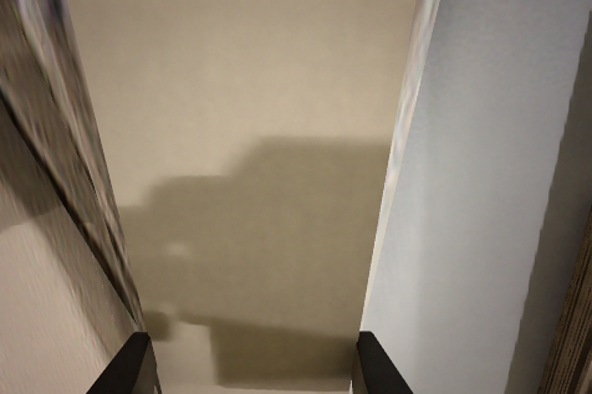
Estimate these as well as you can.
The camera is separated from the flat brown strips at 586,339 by 6.4in.
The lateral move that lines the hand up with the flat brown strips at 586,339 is 4.2in to the right.
